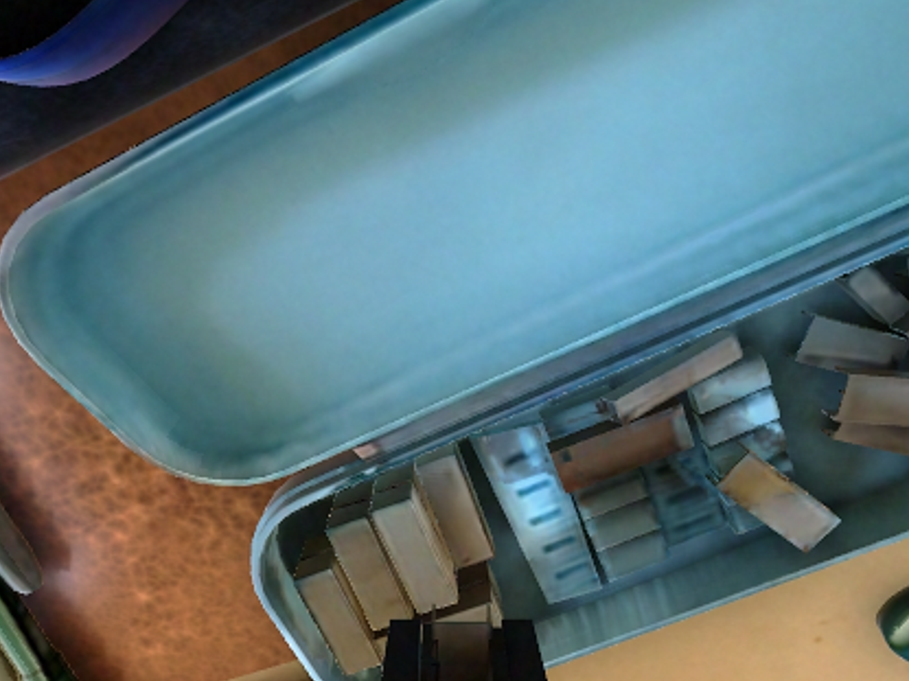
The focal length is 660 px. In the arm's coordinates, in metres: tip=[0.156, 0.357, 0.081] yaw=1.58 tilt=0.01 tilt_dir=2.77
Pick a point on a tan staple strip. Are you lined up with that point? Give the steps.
Tan staple strip: pixel (739, 485)
Going straight down, the gripper lands at: (454, 551)
Error right in the picture ~ 0.070 m
Error up in the picture ~ 0.028 m
Picture right, in the arm's axes = (cos(yaw), sin(yaw)) = (cos(1.58), sin(1.58)) = (-0.009, 1.000)
Picture up, in the arm's axes = (-sin(yaw), cos(yaw)) = (-1.000, -0.009)
Move = error right * picture right + error up * picture up = 0.070 * (-0.009, 1.000) + 0.028 * (-1.000, -0.009) = (-0.029, 0.070) m
Goal = tip + move = (0.156, 0.357) + (-0.029, 0.070) = (0.127, 0.427) m
Distance to move = sqrt((-0.029)**2 + 0.070**2) = 0.076 m
Lined up (within 0.02 m)? 0.076 >= 0.02, so no
